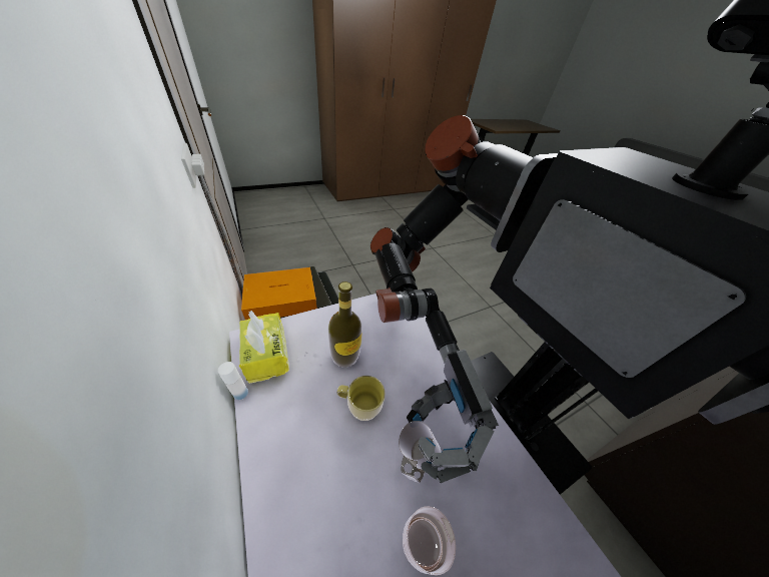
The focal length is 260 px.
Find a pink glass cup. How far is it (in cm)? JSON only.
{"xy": [437, 549], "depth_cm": 47.3}
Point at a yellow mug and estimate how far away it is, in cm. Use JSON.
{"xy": [367, 406], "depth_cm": 64.7}
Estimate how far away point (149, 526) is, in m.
0.24
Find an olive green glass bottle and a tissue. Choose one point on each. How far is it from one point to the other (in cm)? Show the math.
Olive green glass bottle: pixel (338, 342), depth: about 63.2 cm
Tissue: pixel (253, 325), depth: about 61.5 cm
Gap in the image plane: about 20.0 cm
Depth gap = 63.2 - 61.5 = 1.7 cm
Distance = sqrt(gap in the image plane^2 + depth gap^2) = sqrt(20.0^2 + 1.7^2) = 20.1 cm
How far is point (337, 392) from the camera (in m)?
0.61
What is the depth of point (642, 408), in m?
0.37
